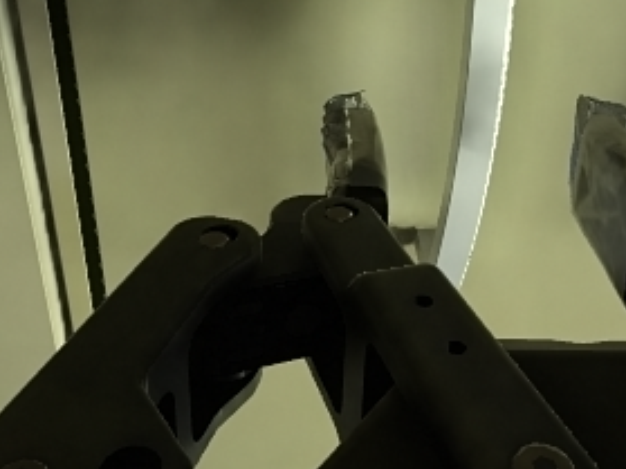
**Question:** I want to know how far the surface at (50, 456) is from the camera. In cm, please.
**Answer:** Roughly 8.4 cm

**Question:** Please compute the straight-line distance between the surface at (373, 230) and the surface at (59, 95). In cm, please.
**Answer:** Roughly 11.0 cm

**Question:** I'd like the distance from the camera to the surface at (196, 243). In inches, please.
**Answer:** Roughly 4.6 in

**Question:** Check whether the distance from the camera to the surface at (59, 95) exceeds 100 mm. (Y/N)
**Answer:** Y

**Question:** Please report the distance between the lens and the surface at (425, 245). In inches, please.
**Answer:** Roughly 9.0 in

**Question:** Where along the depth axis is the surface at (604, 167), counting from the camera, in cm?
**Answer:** Roughly 15.4 cm

